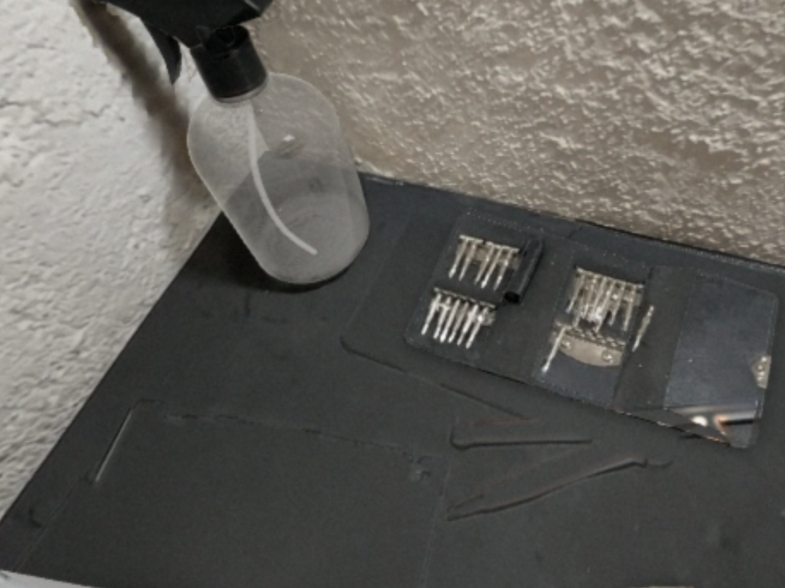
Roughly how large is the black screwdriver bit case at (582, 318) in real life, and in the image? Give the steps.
Physical span ≈ 20.2 cm
Endpoints: (432, 274), (768, 373)
Apparent span = √((768 − 432)² + (373 − 274)²) = 350 px
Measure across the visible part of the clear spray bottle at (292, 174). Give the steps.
Physical span ≈ 7.9 cm
Endpoints: (216, 200), (350, 155)
Apparent span = √((350 − 216)² + (200 − 155)²) = 141 px
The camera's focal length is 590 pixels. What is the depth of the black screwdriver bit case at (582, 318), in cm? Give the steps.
Distance = focal length × physical span / apparent span = 590 × 20.2 / 350 = 34.1 cm
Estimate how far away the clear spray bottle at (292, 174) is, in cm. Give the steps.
Distance = focal length × physical span / apparent span = 590 × 7.9 / 141 = 33.1 cm
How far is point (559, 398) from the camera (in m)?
0.329
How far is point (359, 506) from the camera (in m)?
0.310
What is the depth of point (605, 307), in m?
0.348
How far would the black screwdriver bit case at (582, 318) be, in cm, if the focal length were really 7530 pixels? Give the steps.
Distance = focal length × physical span / apparent span = 7530 × 20.2 / 350 = 434.6 cm
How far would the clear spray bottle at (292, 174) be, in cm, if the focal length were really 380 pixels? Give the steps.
Distance = focal length × physical span / apparent span = 380 × 7.9 / 141 = 21.3 cm
